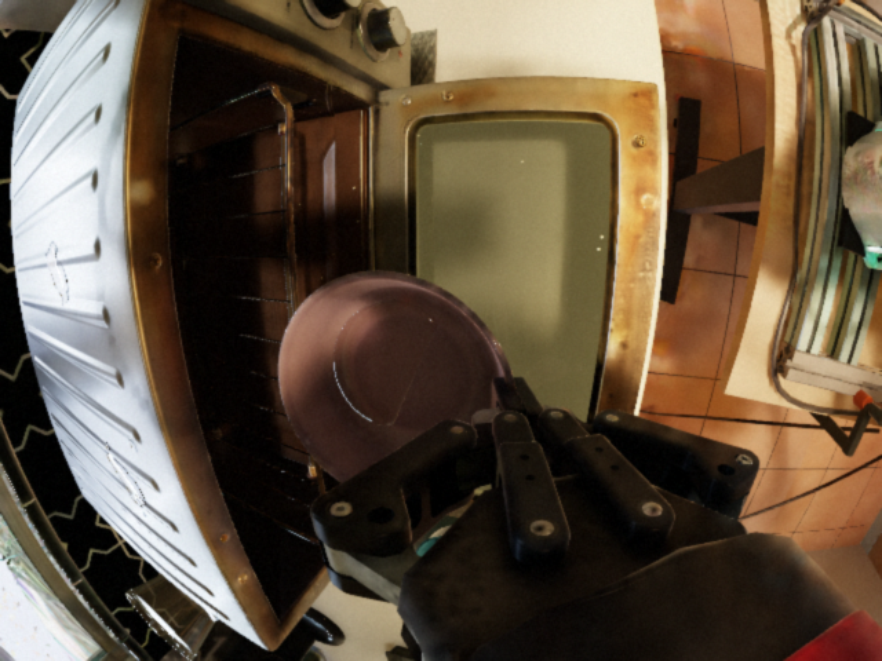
How far left or right should I steer the arm to line up with the oven rack @ <288, 145>?
(A) 110 mm right (B) 110 mm left

B

What is the vertical displacement of the oven rack @ <288, 145> from the gripper axis in the gripper frame?
(A) 124 mm down (B) 124 mm up

B

